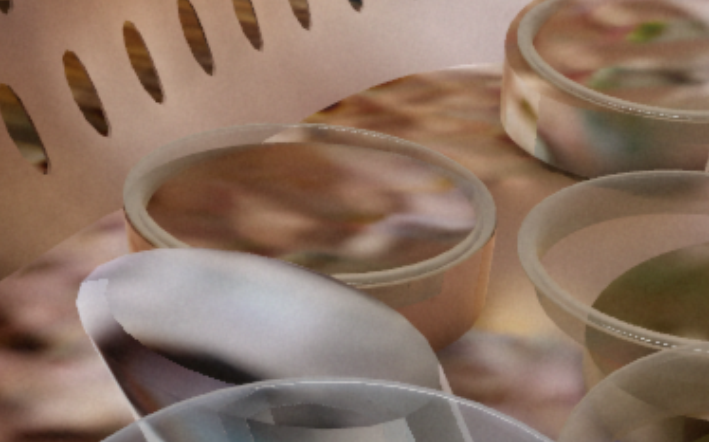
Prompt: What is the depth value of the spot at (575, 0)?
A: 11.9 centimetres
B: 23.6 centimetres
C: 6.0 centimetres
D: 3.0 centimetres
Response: B

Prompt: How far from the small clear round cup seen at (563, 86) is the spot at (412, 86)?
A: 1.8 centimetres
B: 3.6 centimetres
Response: B

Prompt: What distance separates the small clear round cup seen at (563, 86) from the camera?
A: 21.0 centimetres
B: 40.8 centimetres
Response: A

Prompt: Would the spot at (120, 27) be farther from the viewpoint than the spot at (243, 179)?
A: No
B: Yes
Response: B

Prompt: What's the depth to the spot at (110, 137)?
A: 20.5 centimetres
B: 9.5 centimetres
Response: A

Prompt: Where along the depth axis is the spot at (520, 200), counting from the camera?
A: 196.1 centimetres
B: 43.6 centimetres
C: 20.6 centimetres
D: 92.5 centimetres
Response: C

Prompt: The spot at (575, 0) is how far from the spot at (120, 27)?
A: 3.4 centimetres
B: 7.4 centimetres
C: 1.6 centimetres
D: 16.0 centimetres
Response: B

